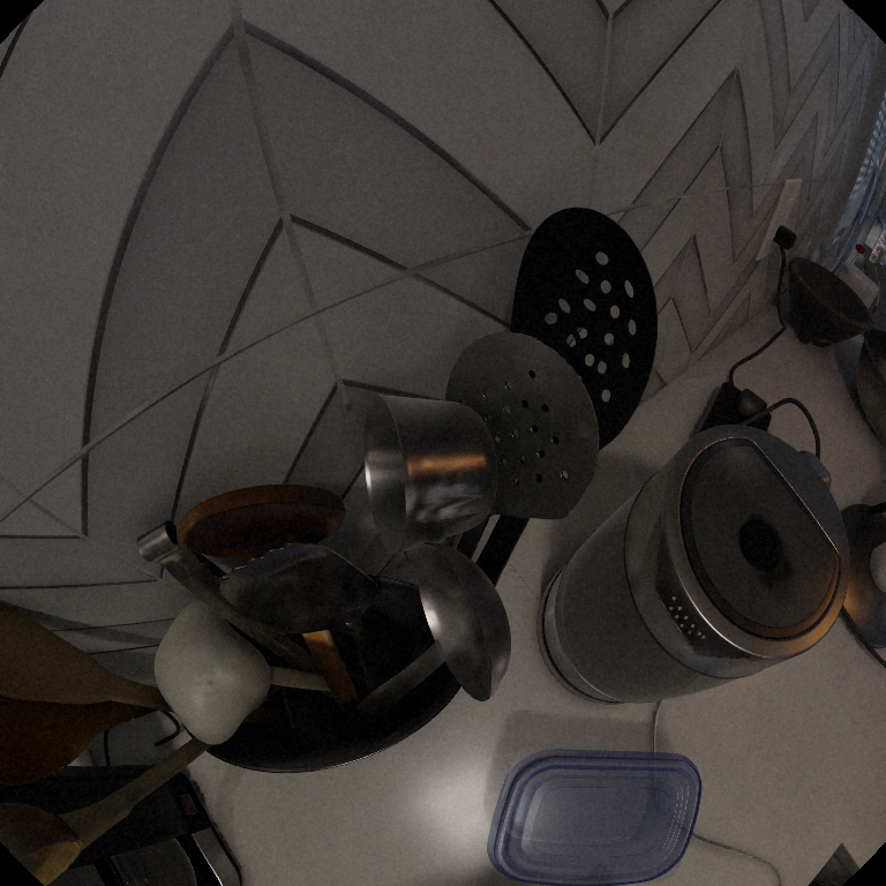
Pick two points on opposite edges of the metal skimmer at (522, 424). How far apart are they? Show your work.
Physical span ≈ 7.9 cm
Opposite edges: (516, 332), (529, 517)
Apparent span = √((529 - 516)² + (517 - 332)²) = 185 px
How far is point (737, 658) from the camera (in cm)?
11.8
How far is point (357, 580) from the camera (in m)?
0.210
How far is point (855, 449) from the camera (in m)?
0.422
